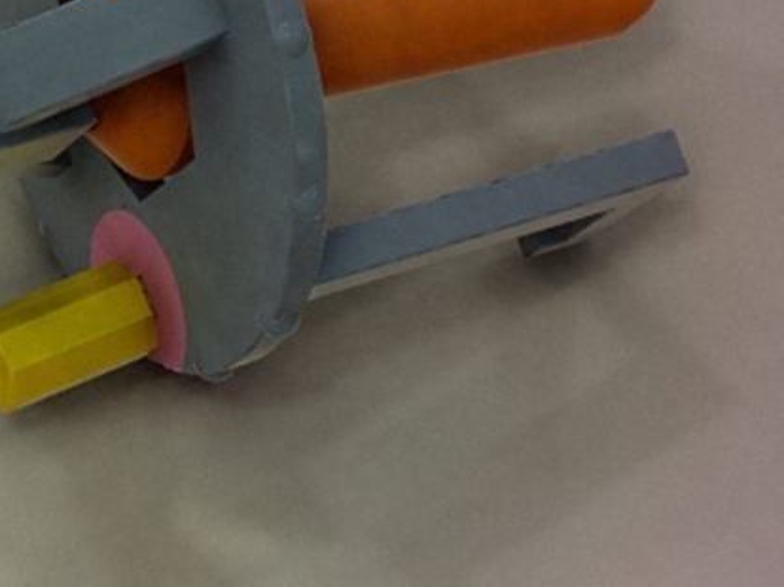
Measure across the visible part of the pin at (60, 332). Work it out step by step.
Actual size ≈ 1.0 cm
Opposite edges: (42, 287), (81, 382)
Apparent size = sqrt((81 - 42)^2 + (382 - 287)^2) = 103 px
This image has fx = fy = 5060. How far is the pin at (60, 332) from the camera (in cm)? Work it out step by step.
Distance from the camera = focal length * actual size / apparent size = 5060 * 1.0 / 103 = 49.1 cm
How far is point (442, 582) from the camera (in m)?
0.503
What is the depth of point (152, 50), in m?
0.489
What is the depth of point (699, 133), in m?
0.543
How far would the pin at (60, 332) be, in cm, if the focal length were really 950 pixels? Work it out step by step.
Distance from the camera = focal length * actual size / apparent size = 950 * 1.0 / 103 = 9.2 cm
